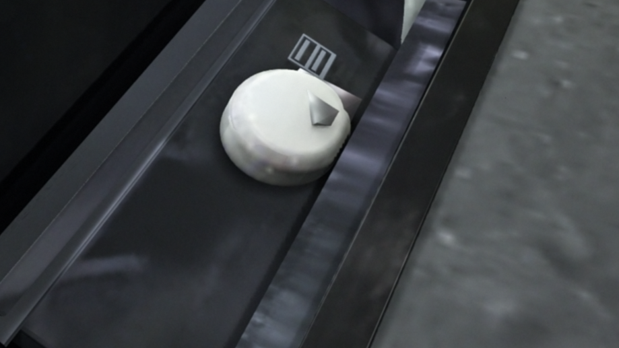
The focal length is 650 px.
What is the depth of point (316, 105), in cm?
20.3
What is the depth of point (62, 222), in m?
0.18
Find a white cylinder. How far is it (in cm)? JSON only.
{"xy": [270, 133], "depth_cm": 19.4}
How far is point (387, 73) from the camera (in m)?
0.21
